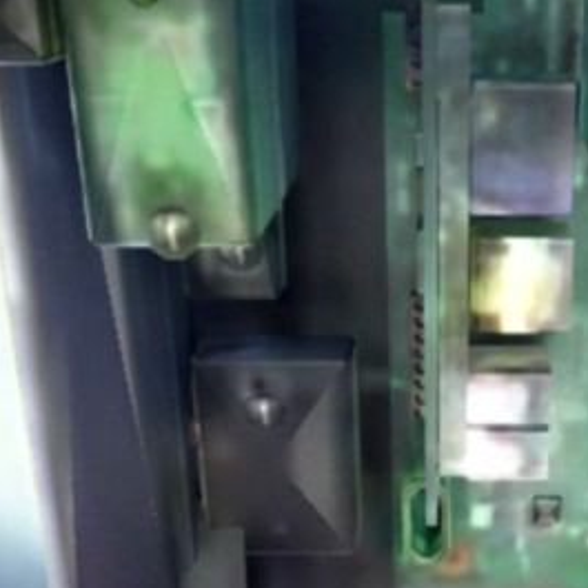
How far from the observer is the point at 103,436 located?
7.40 inches

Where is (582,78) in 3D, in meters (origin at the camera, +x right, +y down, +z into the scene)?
(0.041, -0.030, 0.174)

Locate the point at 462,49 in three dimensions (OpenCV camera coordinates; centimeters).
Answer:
(2.1, -3.0, 15.6)

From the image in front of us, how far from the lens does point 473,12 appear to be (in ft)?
0.584

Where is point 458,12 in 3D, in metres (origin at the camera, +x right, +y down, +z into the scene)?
(0.021, -0.035, 0.156)

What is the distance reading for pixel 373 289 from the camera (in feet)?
0.628

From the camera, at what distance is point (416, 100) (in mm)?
181

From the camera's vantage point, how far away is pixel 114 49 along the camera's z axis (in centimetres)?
14.1

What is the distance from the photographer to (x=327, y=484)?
0.189 metres

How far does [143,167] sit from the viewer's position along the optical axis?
0.144 metres

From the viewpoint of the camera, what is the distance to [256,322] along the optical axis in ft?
0.641

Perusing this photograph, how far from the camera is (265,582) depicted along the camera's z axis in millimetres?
209
